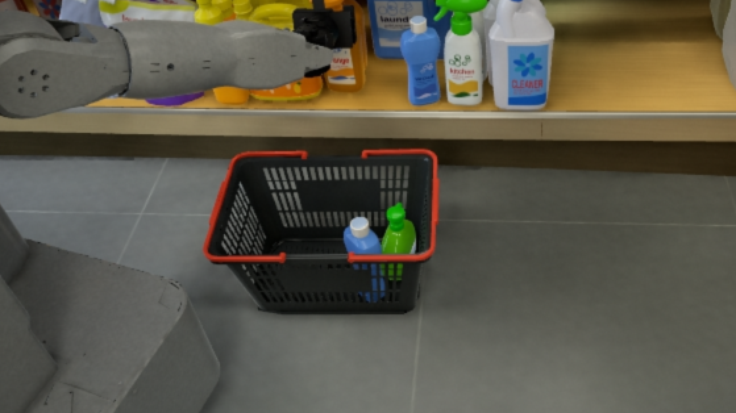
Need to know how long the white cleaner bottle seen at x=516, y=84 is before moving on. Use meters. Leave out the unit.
0.21
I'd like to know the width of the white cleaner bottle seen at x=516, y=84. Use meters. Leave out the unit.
0.11
